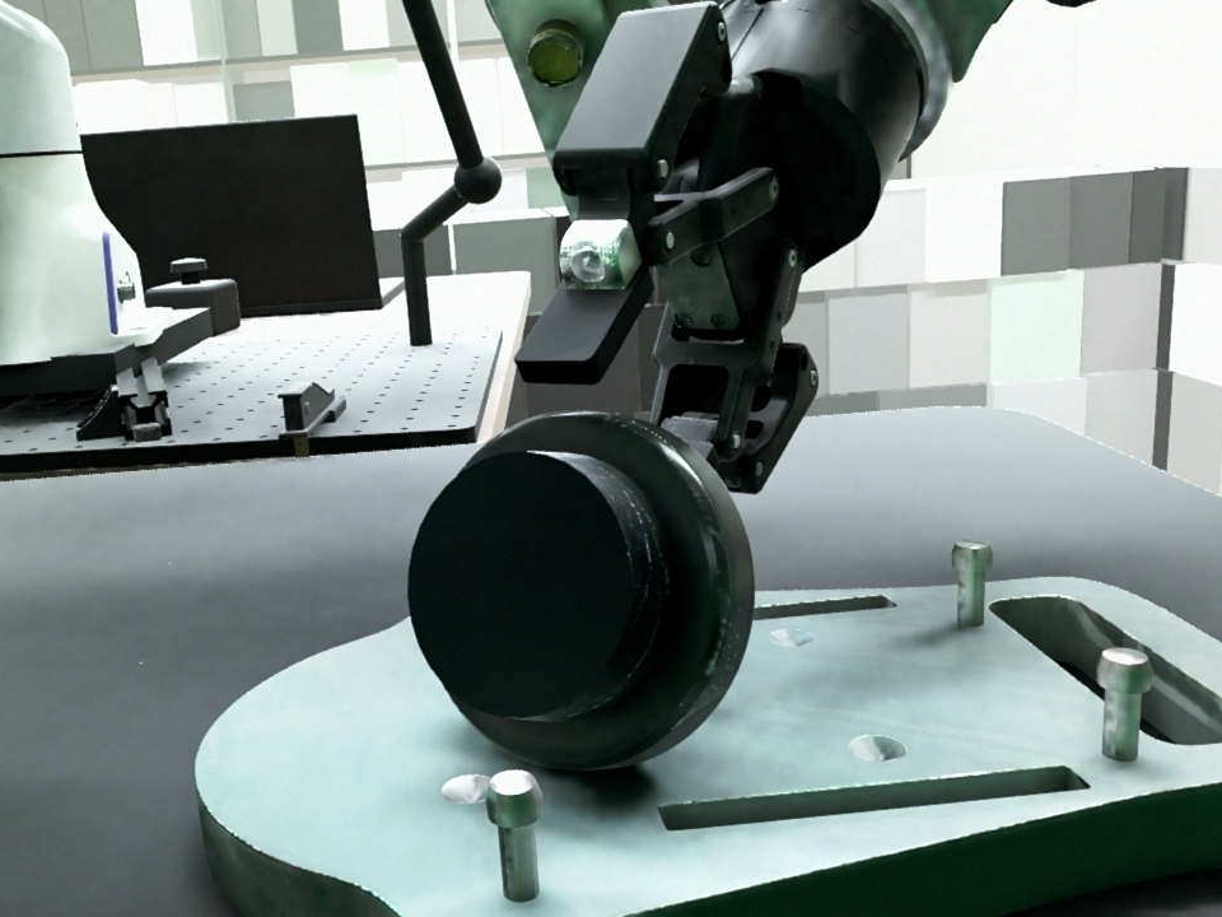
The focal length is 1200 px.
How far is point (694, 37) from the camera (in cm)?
29.9
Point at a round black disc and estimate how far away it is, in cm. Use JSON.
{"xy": [588, 655], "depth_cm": 26.3}
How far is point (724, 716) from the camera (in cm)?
31.3
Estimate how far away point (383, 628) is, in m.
0.449
